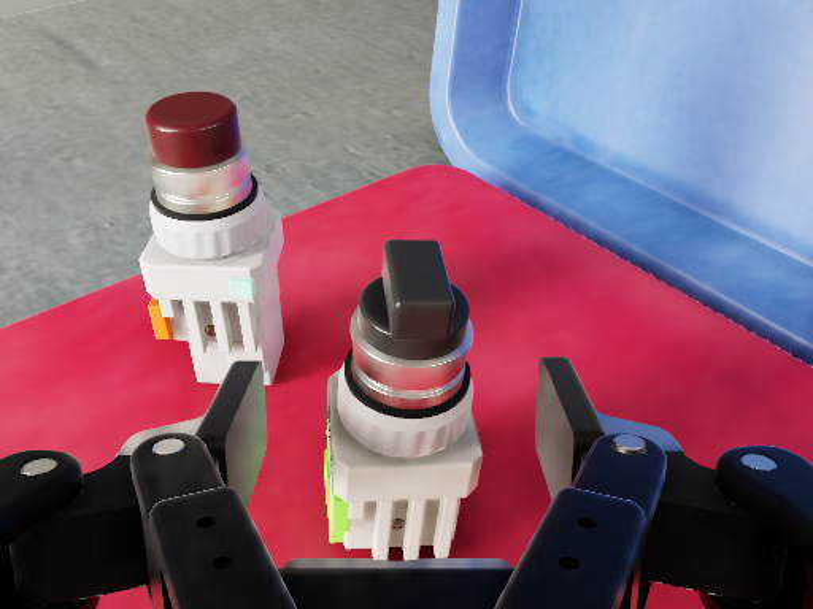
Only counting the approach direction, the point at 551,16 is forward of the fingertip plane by 19.5 cm.
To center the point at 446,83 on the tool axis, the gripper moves 1.9 cm to the right and 5.4 cm up.
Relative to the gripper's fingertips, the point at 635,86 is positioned 9.1 cm to the right, 5.6 cm up and 16.3 cm forward.
